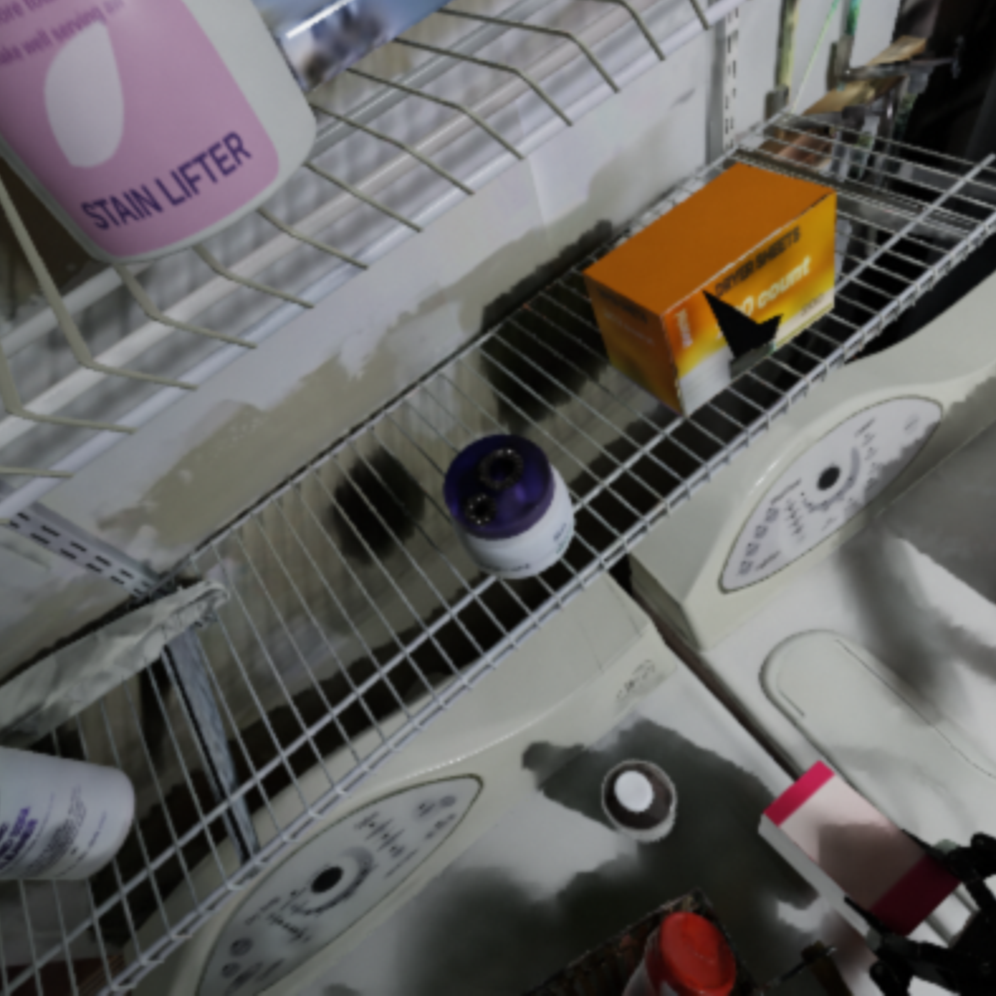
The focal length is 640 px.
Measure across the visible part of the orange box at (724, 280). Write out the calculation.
Physical size ≈ 15.8 cm
Edge pixels: (673, 207), (774, 351)
Size in pixels = √((774 − 673)² + (351 − 207)²) = 176 px
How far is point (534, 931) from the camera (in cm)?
66.3
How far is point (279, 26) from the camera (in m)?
0.259
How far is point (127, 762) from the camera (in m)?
0.838
